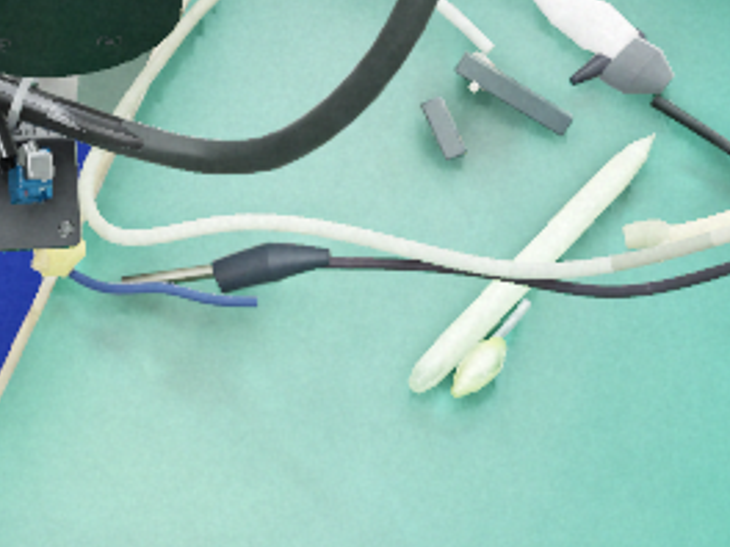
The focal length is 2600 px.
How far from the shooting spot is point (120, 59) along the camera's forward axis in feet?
2.070

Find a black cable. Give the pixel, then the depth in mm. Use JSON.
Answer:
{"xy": [692, 122], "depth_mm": 960}

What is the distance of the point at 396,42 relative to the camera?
1.978ft

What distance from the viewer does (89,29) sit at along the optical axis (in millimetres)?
615

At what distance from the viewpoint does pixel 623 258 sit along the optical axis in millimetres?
817

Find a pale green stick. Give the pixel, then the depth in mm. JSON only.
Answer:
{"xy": [427, 371], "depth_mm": 869}

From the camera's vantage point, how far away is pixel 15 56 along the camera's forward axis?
0.621m

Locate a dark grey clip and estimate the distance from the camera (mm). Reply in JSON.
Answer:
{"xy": [557, 117], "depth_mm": 948}

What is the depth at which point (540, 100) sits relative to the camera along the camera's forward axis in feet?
3.106

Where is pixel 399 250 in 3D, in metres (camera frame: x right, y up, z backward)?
(0.011, 0.008, -0.850)

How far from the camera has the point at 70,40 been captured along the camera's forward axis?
618mm

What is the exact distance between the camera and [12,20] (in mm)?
606
